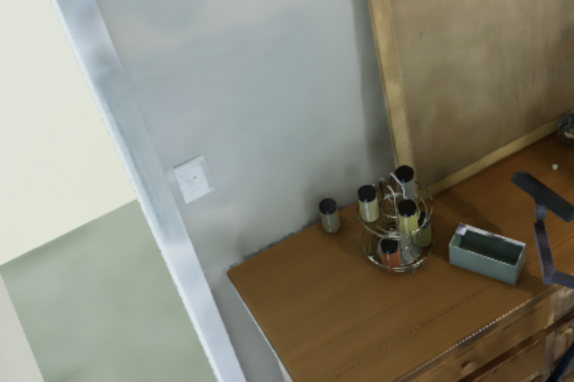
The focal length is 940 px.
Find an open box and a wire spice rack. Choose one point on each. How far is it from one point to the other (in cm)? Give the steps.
Open box: pixel (503, 264), depth: about 218.6 cm
Wire spice rack: pixel (407, 250), depth: about 231.3 cm
Difference across the image: about 22.3 cm
Depth difference = 231.3 - 218.6 = 12.7 cm
Distance = sqrt(difference across the image^2 + depth difference^2) = sqrt(22.3^2 + 12.7^2) = 25.7 cm
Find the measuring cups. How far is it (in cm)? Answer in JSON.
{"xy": [572, 121], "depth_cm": 254.9}
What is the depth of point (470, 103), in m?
2.307
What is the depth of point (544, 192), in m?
2.093
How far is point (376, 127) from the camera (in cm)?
232.0
